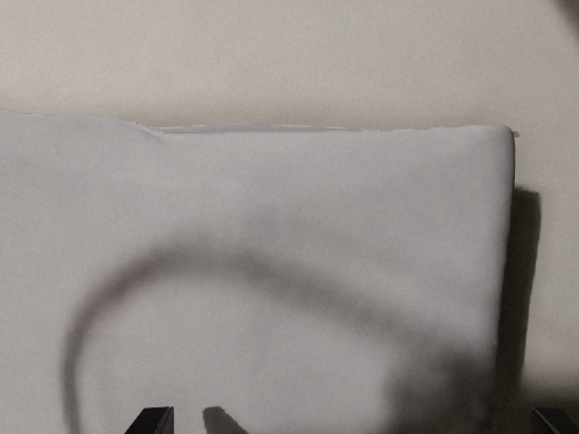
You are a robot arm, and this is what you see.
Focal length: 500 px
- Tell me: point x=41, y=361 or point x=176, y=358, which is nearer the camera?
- point x=176, y=358
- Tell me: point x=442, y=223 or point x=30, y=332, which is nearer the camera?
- point x=442, y=223
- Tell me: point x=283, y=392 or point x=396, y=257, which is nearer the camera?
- point x=396, y=257
